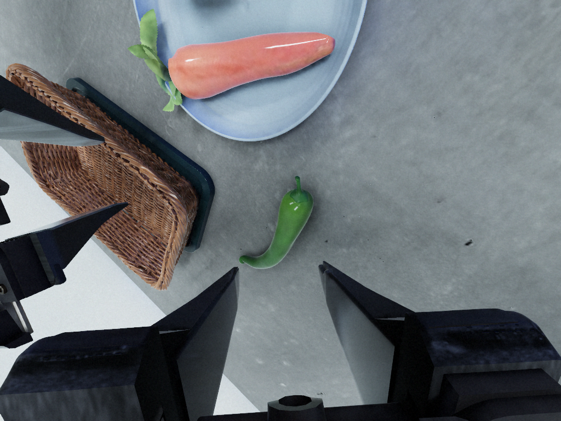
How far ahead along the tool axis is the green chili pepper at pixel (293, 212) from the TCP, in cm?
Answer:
9.4 cm
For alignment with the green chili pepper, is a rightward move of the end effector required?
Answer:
yes
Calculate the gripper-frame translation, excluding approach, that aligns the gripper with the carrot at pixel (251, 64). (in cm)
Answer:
1.7 cm to the left; 12.2 cm up
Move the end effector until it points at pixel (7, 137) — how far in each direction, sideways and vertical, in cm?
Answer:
16.6 cm to the left; 7.1 cm up
